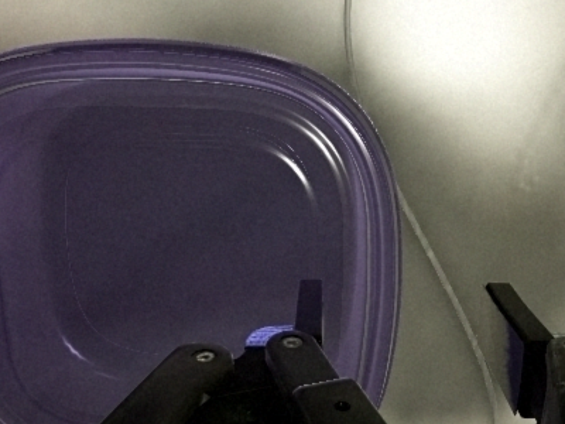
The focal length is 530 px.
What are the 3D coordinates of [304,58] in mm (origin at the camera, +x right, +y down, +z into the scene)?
(9, -63, 219)

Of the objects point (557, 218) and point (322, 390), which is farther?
point (557, 218)

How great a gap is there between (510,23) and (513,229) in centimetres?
8.8

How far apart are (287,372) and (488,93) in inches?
6.36

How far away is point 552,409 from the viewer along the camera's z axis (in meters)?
0.097

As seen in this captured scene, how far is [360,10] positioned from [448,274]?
121 millimetres

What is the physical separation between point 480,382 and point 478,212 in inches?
3.37

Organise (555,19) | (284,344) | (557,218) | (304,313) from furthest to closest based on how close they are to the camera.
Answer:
1. (557,218)
2. (555,19)
3. (304,313)
4. (284,344)

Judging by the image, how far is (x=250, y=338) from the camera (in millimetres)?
131

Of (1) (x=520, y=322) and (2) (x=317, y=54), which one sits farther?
(2) (x=317, y=54)

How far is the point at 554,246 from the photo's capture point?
234 mm

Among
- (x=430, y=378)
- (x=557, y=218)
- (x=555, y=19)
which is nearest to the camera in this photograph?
(x=555, y=19)

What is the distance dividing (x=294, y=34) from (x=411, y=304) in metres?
0.131

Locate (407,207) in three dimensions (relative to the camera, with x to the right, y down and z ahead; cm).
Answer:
(5.5, -0.2, 23.0)

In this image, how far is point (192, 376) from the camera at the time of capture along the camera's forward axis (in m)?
0.106

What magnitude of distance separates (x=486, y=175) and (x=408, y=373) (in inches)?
4.00

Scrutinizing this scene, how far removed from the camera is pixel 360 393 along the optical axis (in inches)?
3.67

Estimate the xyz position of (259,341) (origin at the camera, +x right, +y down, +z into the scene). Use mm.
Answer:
(-6, 31, 130)

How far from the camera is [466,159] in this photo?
22.6 centimetres

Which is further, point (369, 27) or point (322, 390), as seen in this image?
point (369, 27)

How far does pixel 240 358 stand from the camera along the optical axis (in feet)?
0.405

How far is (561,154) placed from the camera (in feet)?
0.731

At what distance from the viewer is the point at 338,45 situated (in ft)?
0.712
